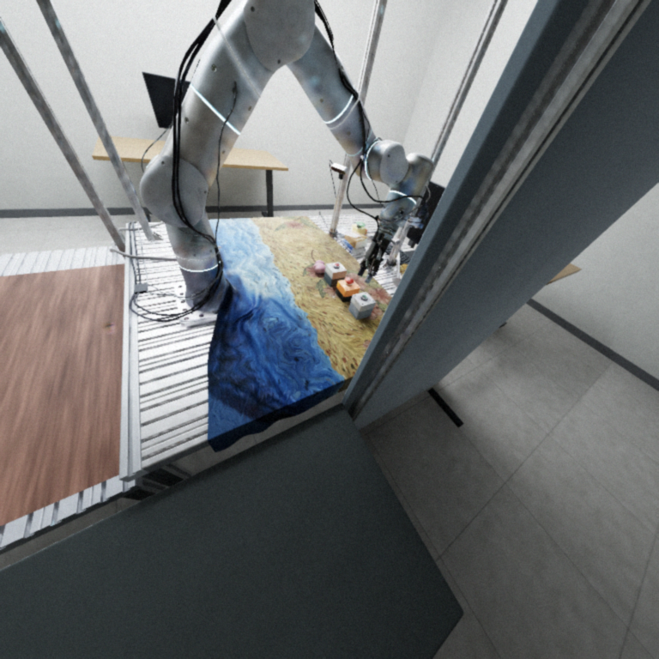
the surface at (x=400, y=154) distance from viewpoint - 62.9 cm
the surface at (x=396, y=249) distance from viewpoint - 112.5 cm
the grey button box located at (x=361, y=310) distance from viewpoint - 85.2 cm
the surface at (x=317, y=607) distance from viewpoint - 42.0 cm
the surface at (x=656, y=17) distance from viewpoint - 22.4 cm
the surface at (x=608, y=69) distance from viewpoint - 24.2 cm
